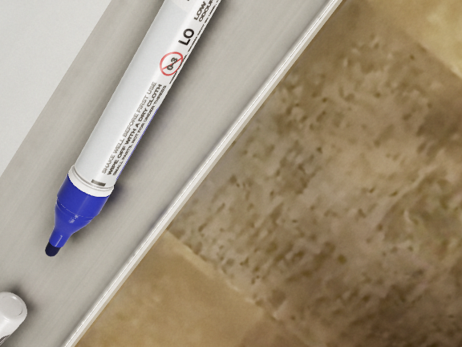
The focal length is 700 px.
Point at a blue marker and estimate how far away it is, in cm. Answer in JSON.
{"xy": [81, 196], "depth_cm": 23.1}
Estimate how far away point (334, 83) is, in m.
1.05
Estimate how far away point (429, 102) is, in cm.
102.9
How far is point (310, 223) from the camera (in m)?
1.12
